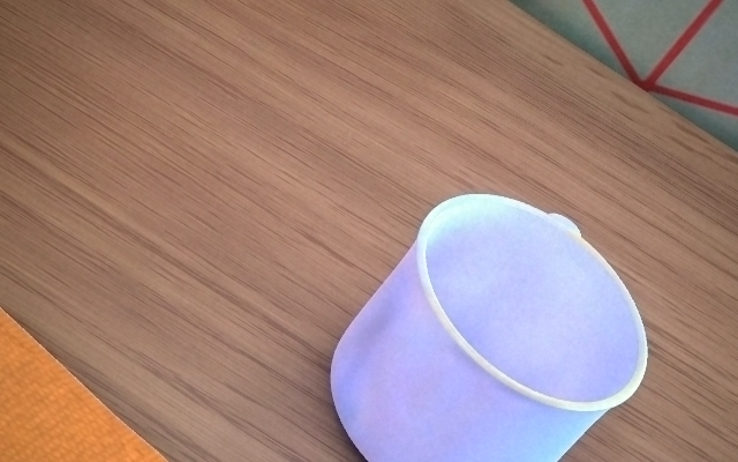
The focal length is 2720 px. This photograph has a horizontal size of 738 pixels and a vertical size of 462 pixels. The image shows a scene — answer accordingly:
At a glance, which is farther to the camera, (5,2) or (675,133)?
(675,133)

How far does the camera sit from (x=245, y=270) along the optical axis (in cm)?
56.3

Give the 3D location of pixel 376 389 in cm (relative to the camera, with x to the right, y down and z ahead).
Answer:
(0.1, 3.1, 53.1)

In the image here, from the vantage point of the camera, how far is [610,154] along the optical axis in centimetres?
65.7

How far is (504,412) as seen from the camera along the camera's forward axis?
1.700 ft

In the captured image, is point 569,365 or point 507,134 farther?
point 507,134

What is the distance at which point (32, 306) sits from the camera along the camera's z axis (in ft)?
1.72

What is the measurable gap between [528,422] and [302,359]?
5.7cm

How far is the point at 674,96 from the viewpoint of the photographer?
27.02 inches

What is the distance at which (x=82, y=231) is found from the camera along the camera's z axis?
1.789 feet

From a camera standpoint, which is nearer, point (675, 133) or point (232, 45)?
point (232, 45)

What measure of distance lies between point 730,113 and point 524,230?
0.15 m

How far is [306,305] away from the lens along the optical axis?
56.5cm

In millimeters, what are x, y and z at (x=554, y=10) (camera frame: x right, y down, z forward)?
(46, -55, 681)

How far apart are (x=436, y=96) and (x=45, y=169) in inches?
4.68

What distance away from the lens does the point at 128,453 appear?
1.649ft

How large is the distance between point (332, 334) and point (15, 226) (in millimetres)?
72

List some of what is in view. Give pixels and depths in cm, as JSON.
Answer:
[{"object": "light purple cup", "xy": [434, 379], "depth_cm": 52.0}]
